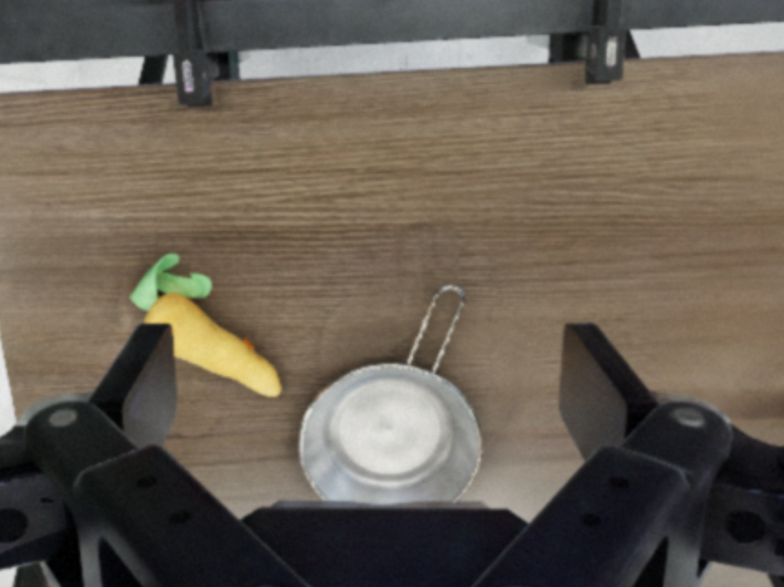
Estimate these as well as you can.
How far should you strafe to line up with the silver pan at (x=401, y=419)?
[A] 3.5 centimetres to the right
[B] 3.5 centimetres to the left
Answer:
A
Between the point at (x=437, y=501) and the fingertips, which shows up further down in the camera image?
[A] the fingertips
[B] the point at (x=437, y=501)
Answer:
B
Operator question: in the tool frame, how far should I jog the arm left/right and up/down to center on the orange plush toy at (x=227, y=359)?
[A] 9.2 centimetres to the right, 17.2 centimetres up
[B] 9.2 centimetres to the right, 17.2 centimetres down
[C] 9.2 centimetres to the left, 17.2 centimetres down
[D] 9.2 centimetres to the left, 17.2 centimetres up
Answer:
C
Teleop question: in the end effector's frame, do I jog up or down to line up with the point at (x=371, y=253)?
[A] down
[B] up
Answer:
A
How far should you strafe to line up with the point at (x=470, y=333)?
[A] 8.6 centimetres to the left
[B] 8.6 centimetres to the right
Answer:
B
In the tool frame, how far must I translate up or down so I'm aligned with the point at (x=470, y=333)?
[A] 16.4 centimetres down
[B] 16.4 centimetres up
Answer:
A
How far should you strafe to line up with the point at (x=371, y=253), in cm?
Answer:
1.2 centimetres to the right
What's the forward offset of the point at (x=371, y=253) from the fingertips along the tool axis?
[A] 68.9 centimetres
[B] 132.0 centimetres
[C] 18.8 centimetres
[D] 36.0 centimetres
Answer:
D
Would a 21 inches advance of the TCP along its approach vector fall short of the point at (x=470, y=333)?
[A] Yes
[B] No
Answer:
B
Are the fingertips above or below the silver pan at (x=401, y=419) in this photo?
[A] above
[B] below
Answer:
A
